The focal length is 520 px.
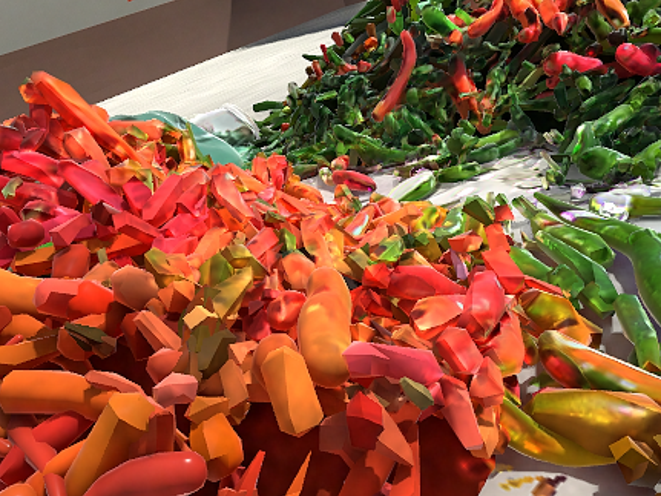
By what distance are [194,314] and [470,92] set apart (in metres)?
0.568

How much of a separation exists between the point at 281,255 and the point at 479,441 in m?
0.166

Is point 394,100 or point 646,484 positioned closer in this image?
point 646,484

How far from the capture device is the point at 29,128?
38.3 centimetres

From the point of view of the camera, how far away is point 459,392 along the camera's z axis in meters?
0.261

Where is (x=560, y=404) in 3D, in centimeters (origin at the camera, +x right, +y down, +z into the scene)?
(12.0, 8.3, 27.8)

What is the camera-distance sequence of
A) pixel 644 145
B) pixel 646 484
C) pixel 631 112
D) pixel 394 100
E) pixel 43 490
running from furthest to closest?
1. pixel 394 100
2. pixel 631 112
3. pixel 644 145
4. pixel 646 484
5. pixel 43 490

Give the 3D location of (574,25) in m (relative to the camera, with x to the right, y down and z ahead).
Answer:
(0.293, -0.268, 0.662)

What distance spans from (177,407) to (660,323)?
0.300 meters

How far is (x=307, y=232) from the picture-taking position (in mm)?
374

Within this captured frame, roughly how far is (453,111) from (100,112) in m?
0.465

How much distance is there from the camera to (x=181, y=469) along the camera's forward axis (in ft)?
0.683

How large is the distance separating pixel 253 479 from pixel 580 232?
12.92 inches

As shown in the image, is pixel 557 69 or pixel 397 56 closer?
pixel 557 69

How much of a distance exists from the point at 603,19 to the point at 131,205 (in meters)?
0.578

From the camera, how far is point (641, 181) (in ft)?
1.663

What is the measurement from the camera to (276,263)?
33.6 cm

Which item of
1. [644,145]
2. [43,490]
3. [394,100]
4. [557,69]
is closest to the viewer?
[43,490]

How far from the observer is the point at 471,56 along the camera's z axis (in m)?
0.740

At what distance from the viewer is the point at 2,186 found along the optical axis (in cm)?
35.6

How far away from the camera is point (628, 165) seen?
0.509 metres

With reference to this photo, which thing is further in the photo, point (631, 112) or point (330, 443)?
point (631, 112)

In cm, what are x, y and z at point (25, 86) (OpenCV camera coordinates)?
(-22.9, -11.9, 37.7)
